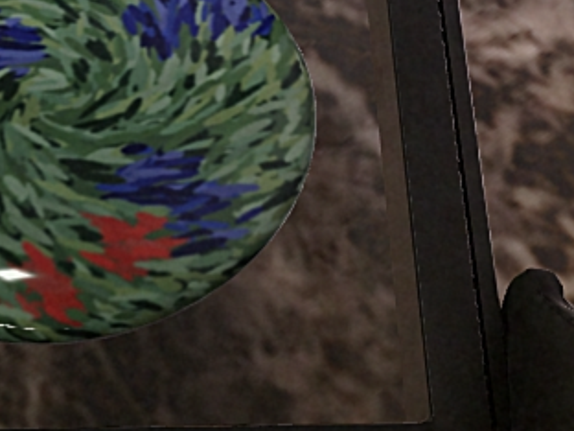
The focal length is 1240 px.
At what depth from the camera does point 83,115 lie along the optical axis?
0.336ft

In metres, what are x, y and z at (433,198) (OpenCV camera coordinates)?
(0.012, -0.001, 0.107)

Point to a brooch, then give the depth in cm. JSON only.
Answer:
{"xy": [72, 159], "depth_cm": 10.0}

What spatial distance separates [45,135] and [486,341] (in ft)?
0.130

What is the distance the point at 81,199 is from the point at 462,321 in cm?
3.2

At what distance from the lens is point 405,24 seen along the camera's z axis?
114 mm

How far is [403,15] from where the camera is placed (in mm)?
115

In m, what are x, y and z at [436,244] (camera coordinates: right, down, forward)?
(0.012, 0.002, 0.105)

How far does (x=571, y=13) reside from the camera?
0.561ft

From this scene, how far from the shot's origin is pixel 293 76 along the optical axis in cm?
10.7

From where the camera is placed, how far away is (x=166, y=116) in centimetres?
10.3

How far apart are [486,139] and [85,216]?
0.257ft

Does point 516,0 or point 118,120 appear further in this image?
point 516,0

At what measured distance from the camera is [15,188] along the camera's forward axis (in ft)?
0.323

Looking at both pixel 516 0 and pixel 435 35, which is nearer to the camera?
pixel 435 35

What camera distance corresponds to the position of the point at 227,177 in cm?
10.0
